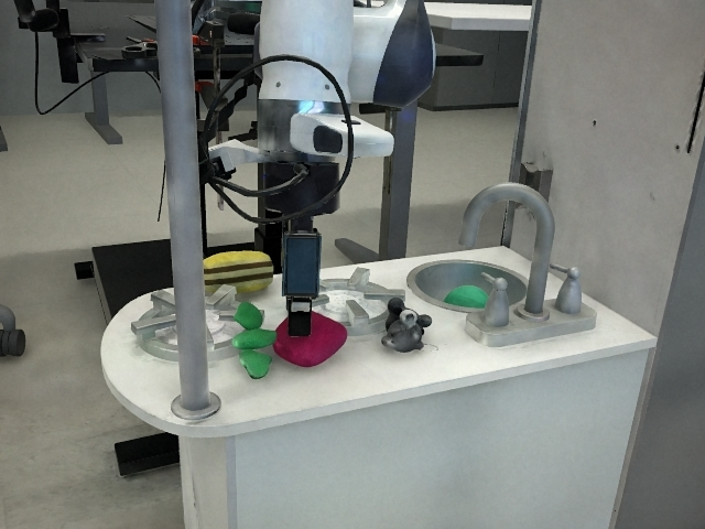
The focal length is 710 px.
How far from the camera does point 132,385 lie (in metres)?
0.67

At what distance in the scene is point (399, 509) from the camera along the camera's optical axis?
0.75 metres

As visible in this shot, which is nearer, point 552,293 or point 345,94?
point 345,94

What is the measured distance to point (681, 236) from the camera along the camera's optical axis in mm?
752

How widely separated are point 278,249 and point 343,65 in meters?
0.57

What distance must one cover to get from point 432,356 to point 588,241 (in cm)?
28.6

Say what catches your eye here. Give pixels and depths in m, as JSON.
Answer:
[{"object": "grey faucet spout", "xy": [539, 256], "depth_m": 0.770}, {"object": "faucet handle", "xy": [500, 310], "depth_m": 0.768}, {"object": "black scissors", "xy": [147, 49], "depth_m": 0.921}, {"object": "small grey plush toy", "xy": [403, 320], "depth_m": 0.737}]

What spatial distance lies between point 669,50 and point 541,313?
0.31m

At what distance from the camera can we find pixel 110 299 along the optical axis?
1.54m

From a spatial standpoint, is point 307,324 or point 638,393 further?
point 638,393

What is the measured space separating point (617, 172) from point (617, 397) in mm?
262

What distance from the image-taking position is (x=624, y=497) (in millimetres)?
888

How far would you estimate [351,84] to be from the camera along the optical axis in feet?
2.35

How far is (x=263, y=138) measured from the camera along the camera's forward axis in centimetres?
65.3

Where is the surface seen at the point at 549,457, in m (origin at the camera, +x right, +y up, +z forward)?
(0.226, -0.222, 0.813)

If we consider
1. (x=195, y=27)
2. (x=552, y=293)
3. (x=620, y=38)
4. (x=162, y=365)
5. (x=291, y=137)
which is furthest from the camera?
(x=195, y=27)

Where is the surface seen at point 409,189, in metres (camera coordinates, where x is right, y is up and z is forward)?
(0.150, 0.199, 1.866)

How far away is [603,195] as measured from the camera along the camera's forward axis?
85.2cm
